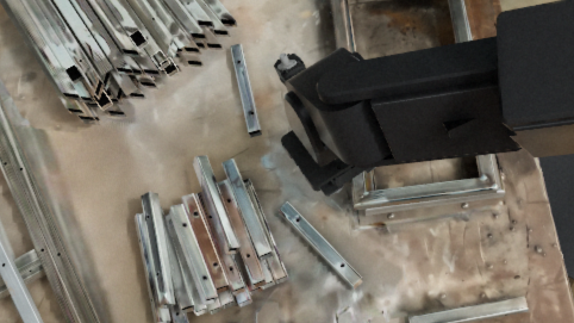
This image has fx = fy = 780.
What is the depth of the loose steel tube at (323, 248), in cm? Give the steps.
Real size ≈ 12.9 cm
Edge pixels: (281, 206), (359, 284)
Size in pixels = √((359 - 281)² + (284 - 206)²) = 110 px
Depth = focal length · real size / size in pixels = 780 · 12.9 / 110 = 91.5 cm
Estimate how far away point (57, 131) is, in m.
0.979
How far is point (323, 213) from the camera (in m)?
0.901
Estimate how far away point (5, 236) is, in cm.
93.0
